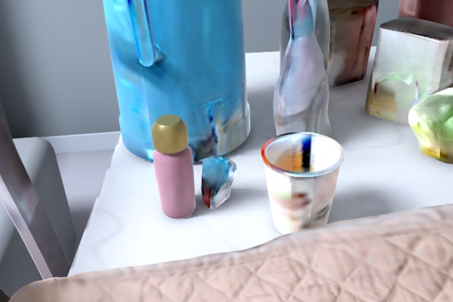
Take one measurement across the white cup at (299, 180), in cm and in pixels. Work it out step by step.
Real size ≈ 6.5 cm
Opposite edges: (267, 187), (338, 173)
Size in pixels = sqrt((338 - 267)^2 + (187 - 173)^2) = 72 px
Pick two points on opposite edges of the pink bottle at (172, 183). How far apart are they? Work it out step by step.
Real size ≈ 3.6 cm
Opposite edges: (157, 185), (193, 181)
Size in pixels = sqrt((193 - 157)^2 + (185 - 181)^2) = 36 px
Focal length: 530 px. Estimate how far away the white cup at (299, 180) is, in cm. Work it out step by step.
Depth = focal length * real size / size in pixels = 530 * 6.5 / 72 = 47.8 cm
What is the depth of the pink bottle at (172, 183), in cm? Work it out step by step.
Depth = focal length * real size / size in pixels = 530 * 3.6 / 36 = 53.0 cm
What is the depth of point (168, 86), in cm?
57.4
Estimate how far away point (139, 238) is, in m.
0.520
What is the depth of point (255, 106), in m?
0.743
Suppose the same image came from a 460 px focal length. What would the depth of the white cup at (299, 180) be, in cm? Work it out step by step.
Depth = focal length * real size / size in pixels = 460 * 6.5 / 72 = 41.5 cm
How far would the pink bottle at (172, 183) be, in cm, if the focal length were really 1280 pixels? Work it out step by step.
Depth = focal length * real size / size in pixels = 1280 * 3.6 / 36 = 128.0 cm
